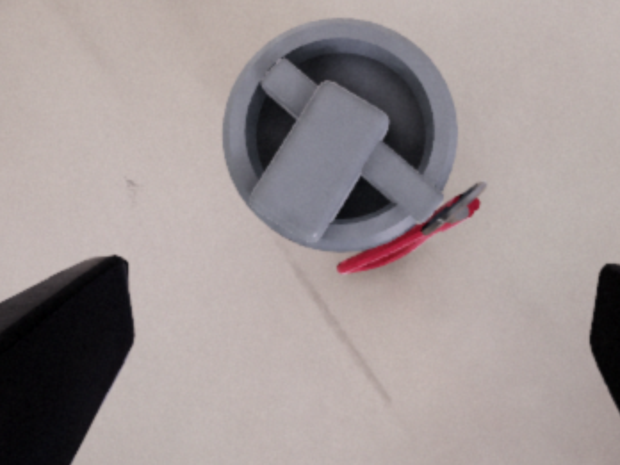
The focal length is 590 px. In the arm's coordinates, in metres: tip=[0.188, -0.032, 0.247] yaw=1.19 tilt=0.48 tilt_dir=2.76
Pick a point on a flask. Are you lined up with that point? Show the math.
Flask: pixel (382, 155)
Going straight down, the gripper lands at: (369, 269)
Offset right in the picture ≈ 0.003 m
Offset up in the picture ≈ 0.041 m
Picture right, in the arm's axes = (cos(yaw), sin(yaw)) = (cos(1.19), sin(1.19)) = (0.372, 0.928)
Picture up, in the arm's axes = (-sin(yaw), cos(yaw)) = (-0.928, 0.372)
Move = offset right × picture right + offset up × picture up = 0.003 × (0.372, 0.928) + 0.041 × (-0.928, 0.372) = (-0.037, 0.018) m
New position = tip + move = (0.188, -0.032) + (-0.037, 0.018) = (0.151, -0.014) m
Distance to move = √((-0.037)² + 0.018²) = 0.041 m
Lined up (within 0.02 m)? 0.041 ≥ 0.02, so no
